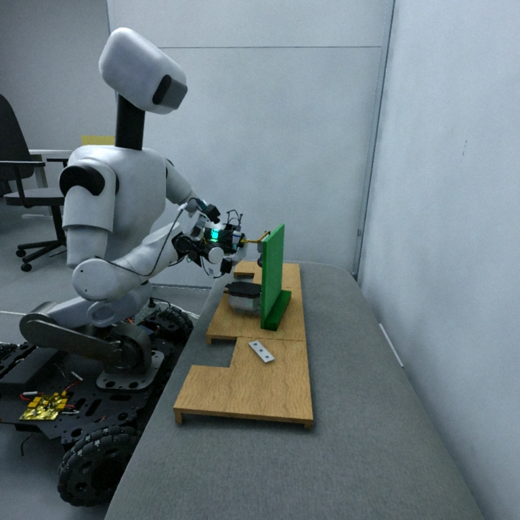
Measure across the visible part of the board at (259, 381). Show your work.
Real size ~ 24.5 cm
Endpoints: (185, 379), (310, 384)
Size in the image = sqrt((310 - 185)**2 + (384 - 379)**2) = 125 px
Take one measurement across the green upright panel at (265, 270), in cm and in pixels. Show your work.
Real size ~ 26.6 cm
Endpoints: (250, 314), (282, 223)
Size in the image = sqrt((282 - 250)**2 + (314 - 223)**2) = 96 px
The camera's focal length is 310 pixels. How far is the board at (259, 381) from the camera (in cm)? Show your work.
Distance = focal length * real size / size in the image = 310 * 24.5 / 125 = 60.8 cm
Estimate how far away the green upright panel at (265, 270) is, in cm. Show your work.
Distance = focal length * real size / size in the image = 310 * 26.6 / 96 = 85.9 cm
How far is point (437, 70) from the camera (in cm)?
86.8
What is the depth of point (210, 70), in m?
1.36
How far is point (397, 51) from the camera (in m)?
1.21
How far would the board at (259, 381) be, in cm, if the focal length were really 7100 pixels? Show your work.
Distance = focal length * real size / size in the image = 7100 * 24.5 / 125 = 1391.6 cm
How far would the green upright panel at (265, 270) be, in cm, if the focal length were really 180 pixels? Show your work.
Distance = focal length * real size / size in the image = 180 * 26.6 / 96 = 49.9 cm
